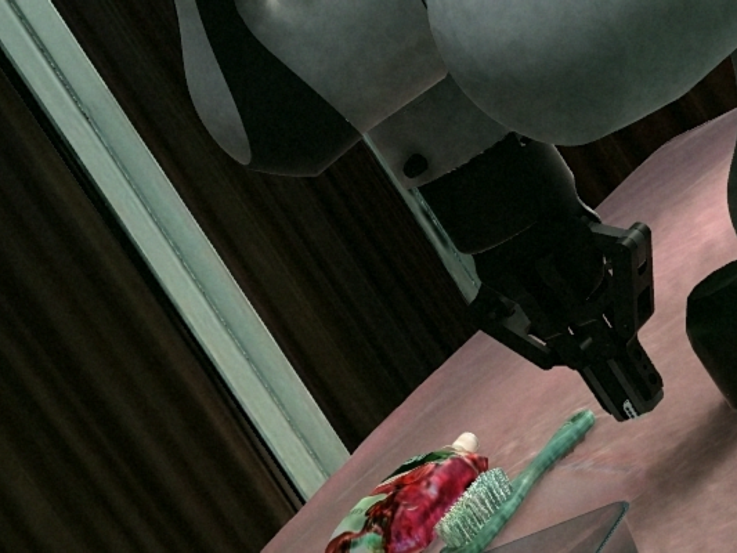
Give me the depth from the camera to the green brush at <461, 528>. 1.74 metres
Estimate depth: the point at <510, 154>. 1.50 metres
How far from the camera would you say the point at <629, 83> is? 1.03 metres
